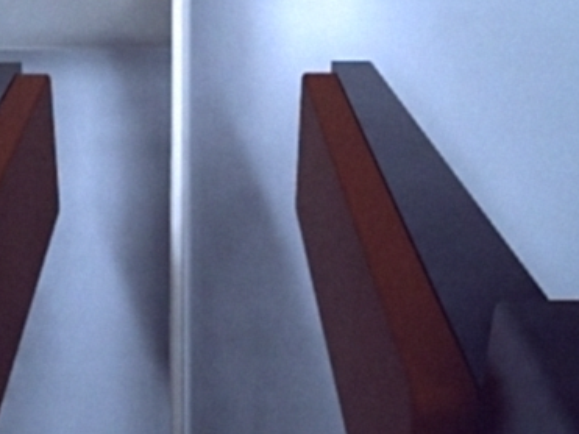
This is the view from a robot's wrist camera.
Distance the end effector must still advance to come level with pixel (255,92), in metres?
0.028
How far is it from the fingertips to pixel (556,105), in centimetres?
5.6
